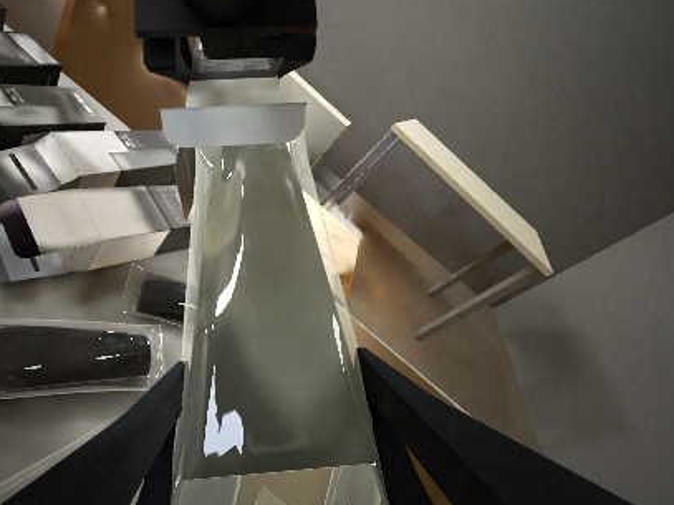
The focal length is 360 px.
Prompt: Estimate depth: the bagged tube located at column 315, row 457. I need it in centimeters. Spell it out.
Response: nine centimetres

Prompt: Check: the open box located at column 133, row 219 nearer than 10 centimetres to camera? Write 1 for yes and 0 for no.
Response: 0

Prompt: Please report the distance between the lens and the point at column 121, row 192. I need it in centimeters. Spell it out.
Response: thirty-three centimetres

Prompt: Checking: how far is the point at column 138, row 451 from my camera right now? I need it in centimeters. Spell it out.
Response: six centimetres

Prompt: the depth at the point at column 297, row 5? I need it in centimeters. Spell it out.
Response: nineteen centimetres

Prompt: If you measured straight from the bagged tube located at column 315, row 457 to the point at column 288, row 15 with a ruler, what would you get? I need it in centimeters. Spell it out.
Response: twenty-one centimetres

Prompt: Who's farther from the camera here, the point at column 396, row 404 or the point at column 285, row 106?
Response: the point at column 285, row 106

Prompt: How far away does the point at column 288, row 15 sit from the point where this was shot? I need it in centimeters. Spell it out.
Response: nineteen centimetres

